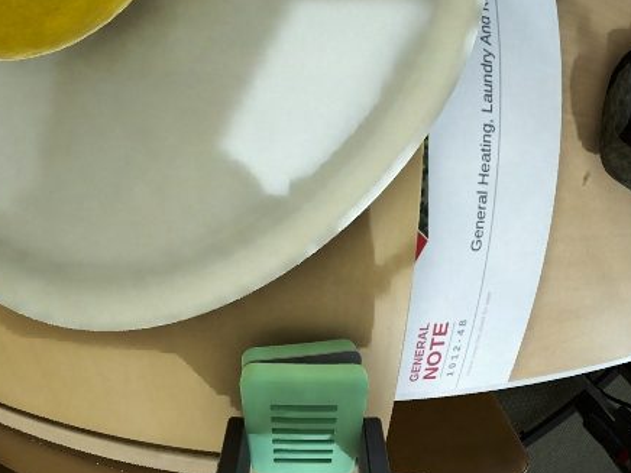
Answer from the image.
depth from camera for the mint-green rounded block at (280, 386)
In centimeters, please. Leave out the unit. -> 10.2
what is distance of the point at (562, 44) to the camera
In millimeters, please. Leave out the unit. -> 122
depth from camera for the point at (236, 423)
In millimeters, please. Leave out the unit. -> 110
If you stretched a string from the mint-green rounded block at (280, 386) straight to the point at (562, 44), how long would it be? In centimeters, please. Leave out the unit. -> 19.0
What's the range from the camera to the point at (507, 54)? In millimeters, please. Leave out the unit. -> 121
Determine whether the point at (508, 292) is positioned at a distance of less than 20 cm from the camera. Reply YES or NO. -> YES
